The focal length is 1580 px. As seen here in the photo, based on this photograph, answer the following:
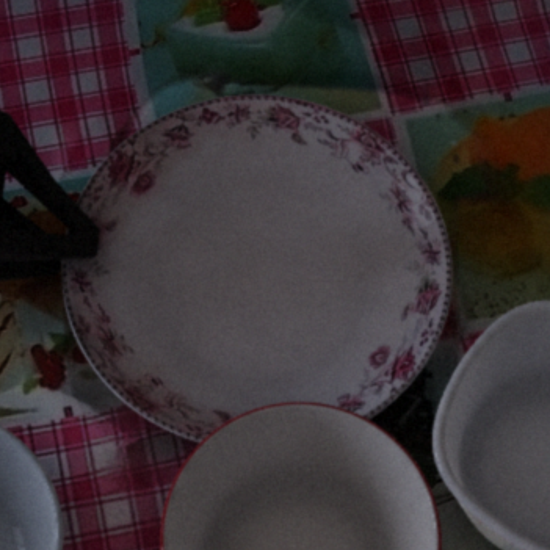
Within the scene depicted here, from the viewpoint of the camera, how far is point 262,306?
0.748 meters

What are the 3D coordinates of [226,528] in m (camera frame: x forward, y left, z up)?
(0.699, 0.021, -0.111)

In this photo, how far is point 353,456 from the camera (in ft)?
2.250

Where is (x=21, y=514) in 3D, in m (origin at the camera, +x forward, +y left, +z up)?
(0.691, 0.109, -0.103)

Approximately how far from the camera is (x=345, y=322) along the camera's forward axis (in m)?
0.746

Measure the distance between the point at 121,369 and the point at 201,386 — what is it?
0.038 meters

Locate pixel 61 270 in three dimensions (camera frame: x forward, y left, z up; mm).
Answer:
(727, 98, 2)

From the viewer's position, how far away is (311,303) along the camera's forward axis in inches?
29.52

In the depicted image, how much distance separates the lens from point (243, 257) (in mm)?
759

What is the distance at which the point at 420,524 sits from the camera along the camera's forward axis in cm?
66.2

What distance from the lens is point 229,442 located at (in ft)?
2.202

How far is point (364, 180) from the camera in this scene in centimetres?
76.5

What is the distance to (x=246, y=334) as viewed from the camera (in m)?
0.742

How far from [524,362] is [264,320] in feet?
0.404

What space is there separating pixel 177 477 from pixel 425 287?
0.519 feet

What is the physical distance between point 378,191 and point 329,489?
149mm
